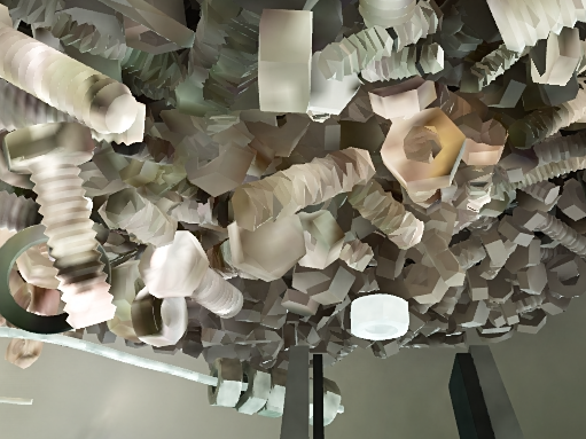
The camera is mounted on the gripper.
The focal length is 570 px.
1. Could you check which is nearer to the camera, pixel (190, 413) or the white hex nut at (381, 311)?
the white hex nut at (381, 311)
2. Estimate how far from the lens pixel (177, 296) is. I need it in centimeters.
approx. 10.7 cm
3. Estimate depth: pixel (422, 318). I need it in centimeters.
approx. 18.1 cm
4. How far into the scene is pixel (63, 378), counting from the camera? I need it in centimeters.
approx. 22.4 cm
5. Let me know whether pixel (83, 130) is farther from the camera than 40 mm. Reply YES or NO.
YES
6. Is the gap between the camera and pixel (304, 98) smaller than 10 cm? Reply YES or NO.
YES
